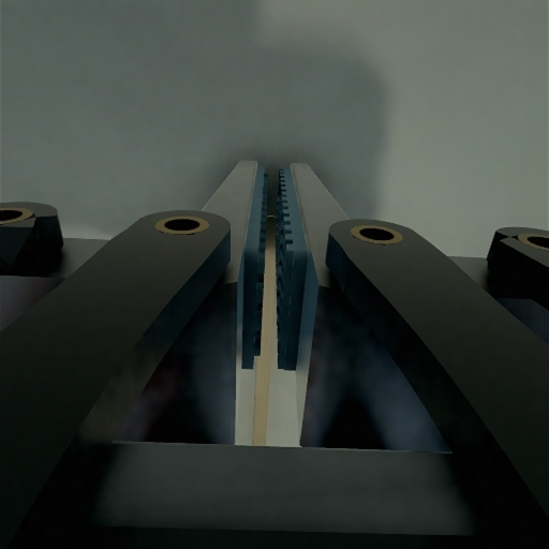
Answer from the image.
the surface at (492, 412) depth estimate: 0.9 inches
the surface at (296, 509) depth estimate: 0.9 inches
the surface at (502, 536) depth estimate: 0.8 inches
